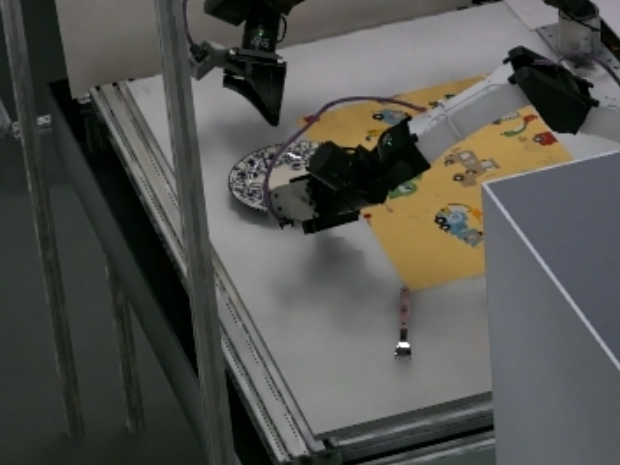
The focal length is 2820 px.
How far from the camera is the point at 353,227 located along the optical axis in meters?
4.39

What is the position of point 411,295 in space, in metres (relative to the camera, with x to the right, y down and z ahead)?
(0.152, 0.094, 4.221)

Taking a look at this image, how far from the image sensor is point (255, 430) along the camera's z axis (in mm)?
4219

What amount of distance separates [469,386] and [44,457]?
4.684 feet

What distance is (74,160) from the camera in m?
4.78

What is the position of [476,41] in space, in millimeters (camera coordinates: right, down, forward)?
(288, -330, 4868)

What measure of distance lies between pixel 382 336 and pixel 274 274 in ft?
0.80

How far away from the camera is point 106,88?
15.937 ft

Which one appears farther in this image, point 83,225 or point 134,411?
point 83,225

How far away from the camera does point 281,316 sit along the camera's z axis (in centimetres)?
420.1

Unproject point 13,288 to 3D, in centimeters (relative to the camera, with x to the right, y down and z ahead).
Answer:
(-60.1, 11.4, 572.3)

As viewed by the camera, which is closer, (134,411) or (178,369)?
(178,369)

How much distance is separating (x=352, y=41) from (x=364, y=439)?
113.9 centimetres

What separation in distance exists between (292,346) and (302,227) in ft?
0.74

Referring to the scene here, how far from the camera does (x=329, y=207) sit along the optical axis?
13.950 ft

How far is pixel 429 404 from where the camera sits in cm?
398.5

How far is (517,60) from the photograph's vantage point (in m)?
4.14

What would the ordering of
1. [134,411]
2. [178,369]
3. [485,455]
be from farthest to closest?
[134,411] → [178,369] → [485,455]

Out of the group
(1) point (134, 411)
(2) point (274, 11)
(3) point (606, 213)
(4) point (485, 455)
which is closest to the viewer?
(3) point (606, 213)

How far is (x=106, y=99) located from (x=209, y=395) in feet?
3.95

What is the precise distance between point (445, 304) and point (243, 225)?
1.314 feet

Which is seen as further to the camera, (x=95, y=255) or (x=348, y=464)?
(x=95, y=255)

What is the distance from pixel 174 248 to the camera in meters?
4.41
